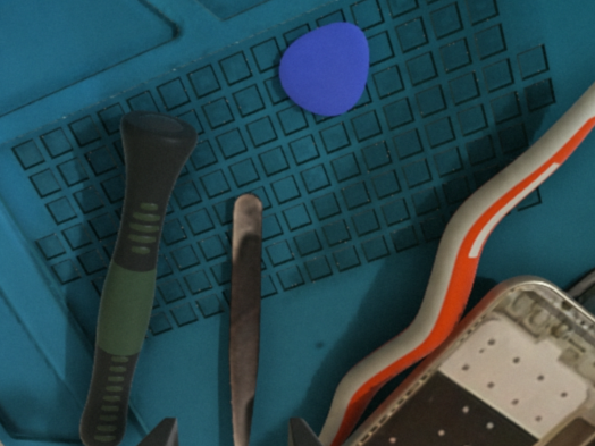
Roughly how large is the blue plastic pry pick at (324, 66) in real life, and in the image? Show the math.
Real size ≈ 2.0 cm
Edge pixels: (324, 26), (324, 115)
Apparent size = 115 - 26 = 89 px
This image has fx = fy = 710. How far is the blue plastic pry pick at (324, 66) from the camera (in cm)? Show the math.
Distance from the camera = focal length · real size / apparent size = 710 · 2.0 / 89 = 16.0 cm
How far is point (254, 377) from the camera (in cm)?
20.5
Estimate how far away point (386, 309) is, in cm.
19.7
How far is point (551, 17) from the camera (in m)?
0.159
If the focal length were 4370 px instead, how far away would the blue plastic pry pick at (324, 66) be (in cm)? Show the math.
Distance from the camera = focal length · real size / apparent size = 4370 · 2.0 / 89 = 98.2 cm
